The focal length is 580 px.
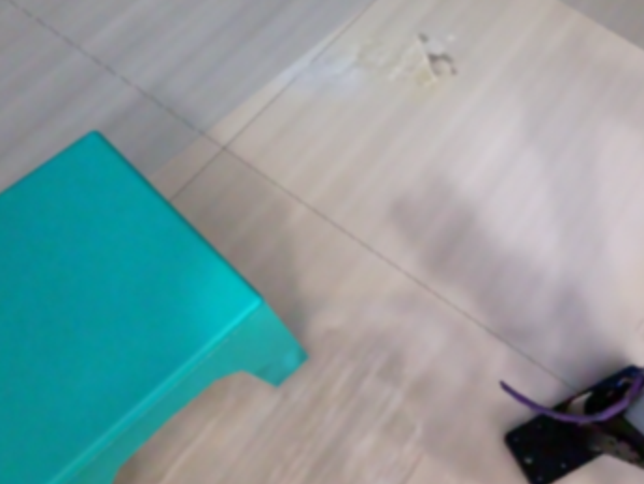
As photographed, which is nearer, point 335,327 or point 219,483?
point 219,483

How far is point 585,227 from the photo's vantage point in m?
0.840

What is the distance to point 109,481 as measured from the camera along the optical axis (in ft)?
1.789

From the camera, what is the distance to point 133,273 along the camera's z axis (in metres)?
0.559

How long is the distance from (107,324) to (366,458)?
34.9 centimetres

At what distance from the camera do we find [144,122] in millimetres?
897

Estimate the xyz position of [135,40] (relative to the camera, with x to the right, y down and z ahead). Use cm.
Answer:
(-31.5, -33.9, 97.0)

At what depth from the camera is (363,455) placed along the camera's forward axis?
69.5 centimetres

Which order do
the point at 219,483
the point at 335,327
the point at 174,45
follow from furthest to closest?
1. the point at 174,45
2. the point at 335,327
3. the point at 219,483

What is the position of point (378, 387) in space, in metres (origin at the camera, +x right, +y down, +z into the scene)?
(0.069, 0.183, 0.731)

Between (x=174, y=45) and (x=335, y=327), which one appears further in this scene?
(x=174, y=45)

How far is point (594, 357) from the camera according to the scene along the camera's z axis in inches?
29.80

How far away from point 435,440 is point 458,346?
0.122 metres

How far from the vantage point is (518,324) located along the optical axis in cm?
77.3

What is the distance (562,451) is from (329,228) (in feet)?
1.321

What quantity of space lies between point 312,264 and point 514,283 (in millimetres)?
275

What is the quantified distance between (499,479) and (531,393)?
113 mm

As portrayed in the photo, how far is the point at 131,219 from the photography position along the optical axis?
0.585 meters

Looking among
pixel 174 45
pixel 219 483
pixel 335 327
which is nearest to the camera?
pixel 219 483

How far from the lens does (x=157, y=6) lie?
1.005 m

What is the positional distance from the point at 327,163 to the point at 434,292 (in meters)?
0.249

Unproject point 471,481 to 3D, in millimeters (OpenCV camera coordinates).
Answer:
(174, 281, 687)
